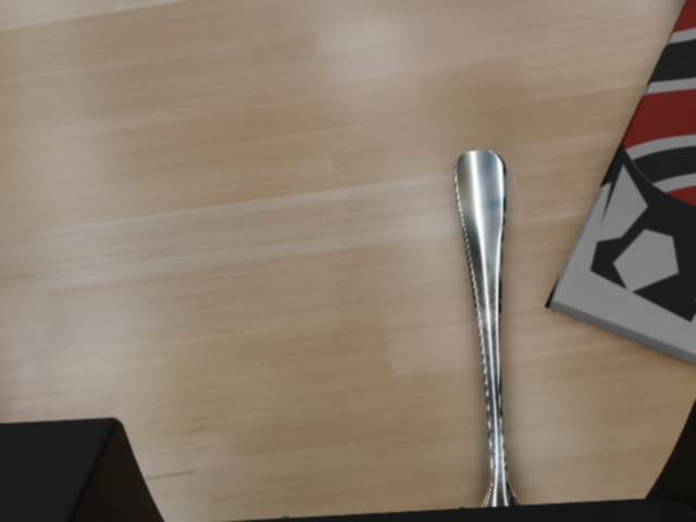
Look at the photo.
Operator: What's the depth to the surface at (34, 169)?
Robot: 29.9 cm.
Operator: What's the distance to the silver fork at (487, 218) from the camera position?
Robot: 26.7 cm.
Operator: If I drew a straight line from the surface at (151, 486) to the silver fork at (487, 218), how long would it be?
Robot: 16.1 cm.
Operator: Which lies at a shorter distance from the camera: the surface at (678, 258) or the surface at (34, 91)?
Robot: The surface at (678, 258).
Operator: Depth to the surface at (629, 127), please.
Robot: 27.4 cm.
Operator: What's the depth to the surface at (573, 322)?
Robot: 25.5 cm.
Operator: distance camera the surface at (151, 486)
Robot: 25.1 cm.
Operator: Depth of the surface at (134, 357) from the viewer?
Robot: 26.8 cm.
